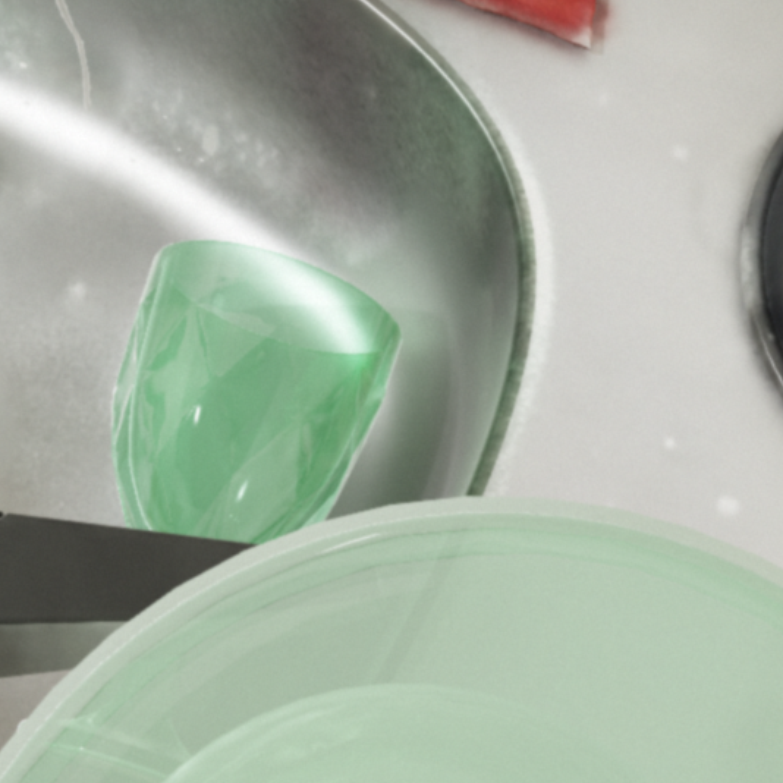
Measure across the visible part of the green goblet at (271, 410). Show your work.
True span: about 7.7 cm
Edge pixels: (120, 364), (366, 440)
Apparent span = sqrt((366 - 120)^2 + (440 - 364)^2) = 257 px
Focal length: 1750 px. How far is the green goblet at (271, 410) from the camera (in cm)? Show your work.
Depth = focal length * true span / apparent span = 1750 * 7.7 / 257 = 52.4 cm
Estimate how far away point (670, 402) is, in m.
0.444
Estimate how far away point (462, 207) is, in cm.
49.7
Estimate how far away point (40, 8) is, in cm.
57.4
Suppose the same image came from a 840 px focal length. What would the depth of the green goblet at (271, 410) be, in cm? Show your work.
Depth = focal length * true span / apparent span = 840 * 7.7 / 257 = 25.2 cm
